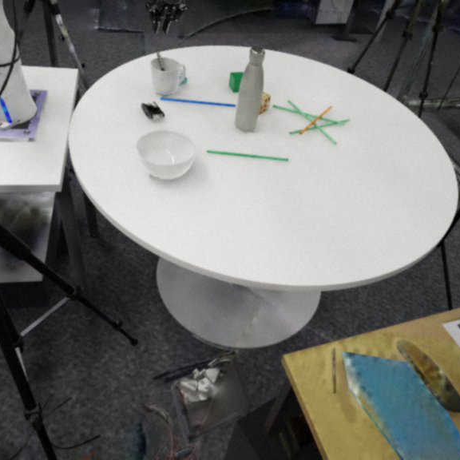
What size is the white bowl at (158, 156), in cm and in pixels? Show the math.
Real size ~ 14.6 cm
Opposite edges: (136, 154), (195, 154)
Apparent size = 195 - 136 = 59 px
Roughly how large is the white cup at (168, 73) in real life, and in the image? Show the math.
Real size ~ 12.2 cm
Opposite edges: (168, 57), (168, 95)
Apparent size = 95 - 57 = 38 px
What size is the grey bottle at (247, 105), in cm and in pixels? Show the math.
Real size ~ 21.5 cm
Opposite edges: (244, 130), (255, 61)
Apparent size = sqrt((255 - 244)**2 + (130 - 61)**2) = 70 px
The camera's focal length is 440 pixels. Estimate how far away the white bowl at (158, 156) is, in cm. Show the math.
Depth = focal length * real size / apparent size = 440 * 14.6 / 59 = 108.9 cm
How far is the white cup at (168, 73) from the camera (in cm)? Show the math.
Depth = focal length * real size / apparent size = 440 * 12.2 / 38 = 141.3 cm
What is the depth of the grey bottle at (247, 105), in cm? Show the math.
Depth = focal length * real size / apparent size = 440 * 21.5 / 70 = 135.1 cm
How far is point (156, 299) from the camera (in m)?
1.77
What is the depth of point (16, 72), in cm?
114.9
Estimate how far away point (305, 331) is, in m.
1.78
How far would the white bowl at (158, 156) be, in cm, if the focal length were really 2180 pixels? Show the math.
Depth = focal length * real size / apparent size = 2180 * 14.6 / 59 = 539.5 cm
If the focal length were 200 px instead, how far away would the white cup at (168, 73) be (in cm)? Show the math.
Depth = focal length * real size / apparent size = 200 * 12.2 / 38 = 64.2 cm
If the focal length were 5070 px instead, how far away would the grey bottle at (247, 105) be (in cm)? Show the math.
Depth = focal length * real size / apparent size = 5070 * 21.5 / 70 = 1557.2 cm
